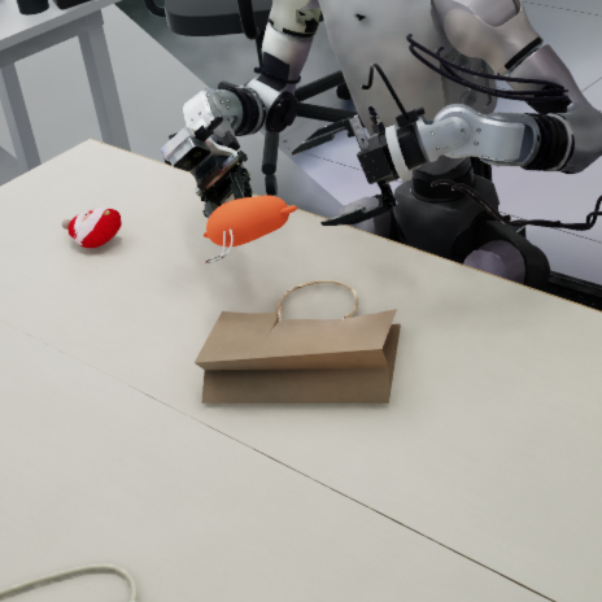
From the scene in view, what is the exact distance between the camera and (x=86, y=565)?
1248mm

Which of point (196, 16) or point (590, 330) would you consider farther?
point (196, 16)

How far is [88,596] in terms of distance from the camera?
3.977 feet

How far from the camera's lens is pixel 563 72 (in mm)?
1545

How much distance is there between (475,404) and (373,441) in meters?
0.120

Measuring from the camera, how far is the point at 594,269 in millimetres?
2966

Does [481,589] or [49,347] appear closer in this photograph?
[481,589]

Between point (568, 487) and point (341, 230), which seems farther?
point (341, 230)

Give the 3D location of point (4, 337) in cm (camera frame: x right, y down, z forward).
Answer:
(-36.5, 4.6, 160.4)

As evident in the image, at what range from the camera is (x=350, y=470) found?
1312 mm

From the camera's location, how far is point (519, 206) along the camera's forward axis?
10.648 ft

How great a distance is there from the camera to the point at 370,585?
1175 mm

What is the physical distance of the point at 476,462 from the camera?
4.253 ft

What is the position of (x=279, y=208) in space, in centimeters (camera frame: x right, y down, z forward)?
(-2.5, -10.8, 151.7)

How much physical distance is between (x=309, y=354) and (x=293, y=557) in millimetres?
248

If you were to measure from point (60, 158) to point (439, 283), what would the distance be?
71.8cm

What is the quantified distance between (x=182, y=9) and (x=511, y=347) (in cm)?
213.0
